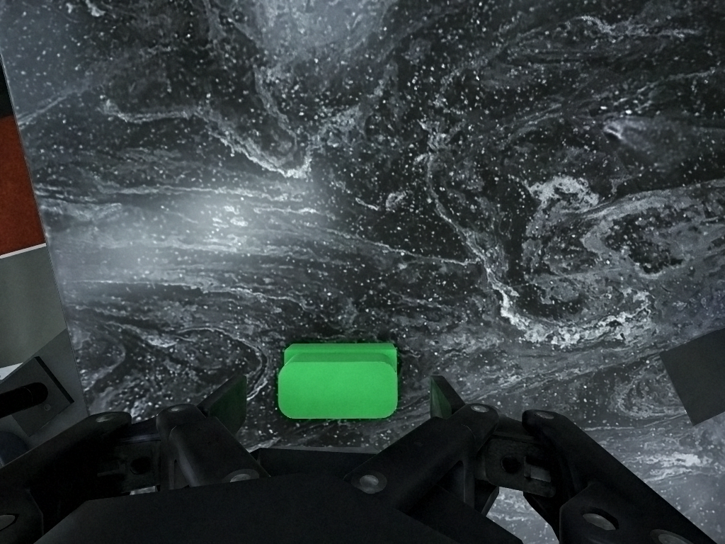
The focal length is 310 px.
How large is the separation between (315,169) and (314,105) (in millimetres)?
41

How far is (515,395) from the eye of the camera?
0.194 meters

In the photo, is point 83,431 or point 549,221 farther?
point 549,221

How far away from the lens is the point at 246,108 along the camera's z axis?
0.199m

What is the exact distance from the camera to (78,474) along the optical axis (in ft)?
0.309

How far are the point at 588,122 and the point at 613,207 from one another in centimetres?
5.6

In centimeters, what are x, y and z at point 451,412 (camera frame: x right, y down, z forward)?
(3.2, 5.0, 11.2)

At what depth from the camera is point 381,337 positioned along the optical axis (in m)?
0.195

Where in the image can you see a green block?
[323, 380]

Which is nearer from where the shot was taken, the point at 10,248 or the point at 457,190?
the point at 457,190

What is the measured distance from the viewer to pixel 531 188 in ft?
0.650

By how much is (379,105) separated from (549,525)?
0.918ft

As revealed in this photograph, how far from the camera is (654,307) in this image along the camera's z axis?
0.196m

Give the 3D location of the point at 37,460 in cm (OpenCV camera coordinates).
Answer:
(-7.7, 4.5, 7.5)

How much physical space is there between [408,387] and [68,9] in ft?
1.056

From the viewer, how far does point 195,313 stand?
0.640 feet

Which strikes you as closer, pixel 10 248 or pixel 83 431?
pixel 83 431

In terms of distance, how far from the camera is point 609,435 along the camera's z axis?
19.4 cm
